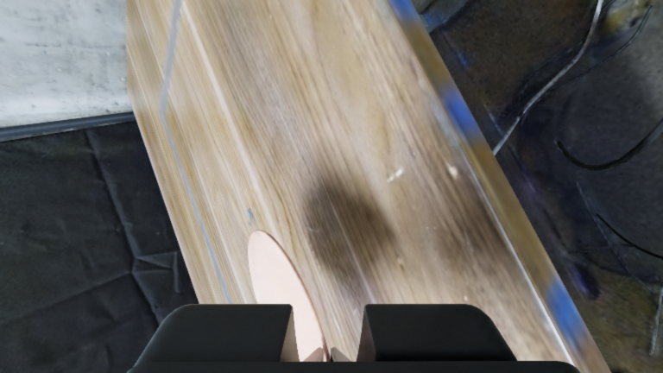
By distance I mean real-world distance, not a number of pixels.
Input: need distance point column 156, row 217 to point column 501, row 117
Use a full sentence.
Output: The segment joining point column 156, row 217 and point column 501, row 117 has a length of 99.5 centimeters.
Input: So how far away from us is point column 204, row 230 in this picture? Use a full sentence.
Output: Relative to the camera, point column 204, row 230 sits at a depth of 53.0 centimeters.
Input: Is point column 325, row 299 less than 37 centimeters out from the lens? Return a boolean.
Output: true
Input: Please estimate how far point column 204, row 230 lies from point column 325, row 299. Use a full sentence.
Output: The estimated distance from point column 325, row 299 to point column 204, row 230 is 33.6 centimeters.
